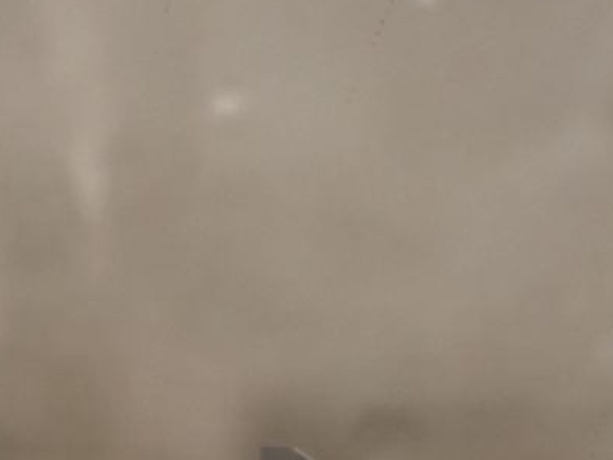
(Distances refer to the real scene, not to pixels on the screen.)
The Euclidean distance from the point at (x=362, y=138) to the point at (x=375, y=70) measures 0.7 cm.
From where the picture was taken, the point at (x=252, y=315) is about 11.9 cm away.
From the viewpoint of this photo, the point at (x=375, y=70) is 11.1 cm away.
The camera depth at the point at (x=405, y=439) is 12.4 cm.
